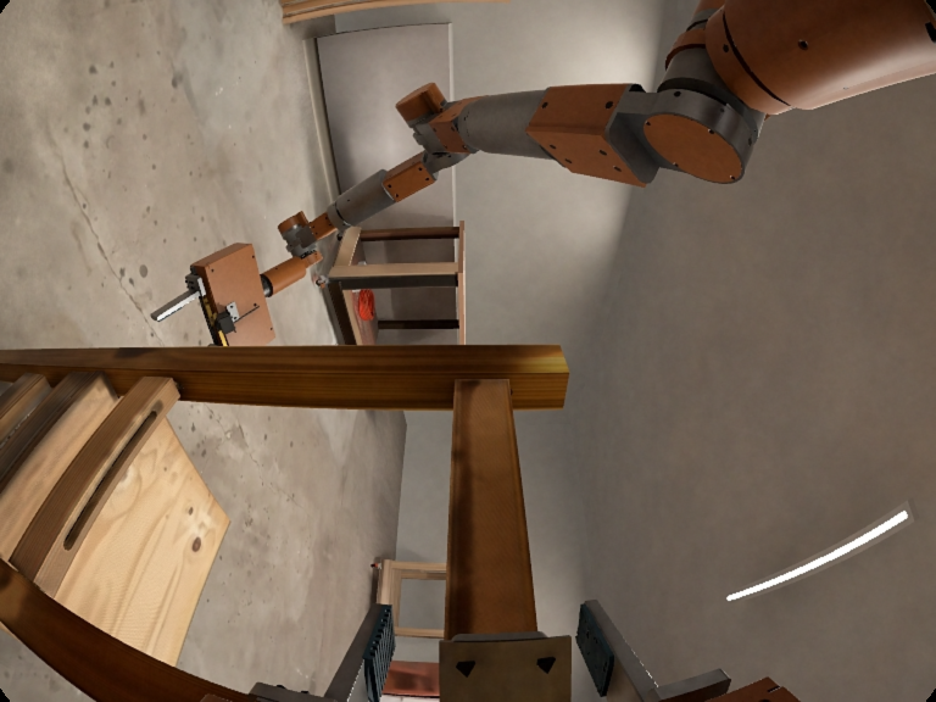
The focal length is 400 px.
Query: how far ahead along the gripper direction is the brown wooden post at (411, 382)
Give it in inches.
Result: 7.2
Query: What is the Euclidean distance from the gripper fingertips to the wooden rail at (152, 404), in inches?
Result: 14.2
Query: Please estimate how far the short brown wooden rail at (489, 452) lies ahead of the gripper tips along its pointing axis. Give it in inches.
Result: 4.5
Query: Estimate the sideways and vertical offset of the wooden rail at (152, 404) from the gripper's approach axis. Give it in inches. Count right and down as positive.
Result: (-12.5, -3.3)
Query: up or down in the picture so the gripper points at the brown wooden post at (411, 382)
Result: up
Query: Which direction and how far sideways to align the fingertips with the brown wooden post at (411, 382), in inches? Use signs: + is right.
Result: -2.2
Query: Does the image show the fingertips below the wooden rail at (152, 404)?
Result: yes
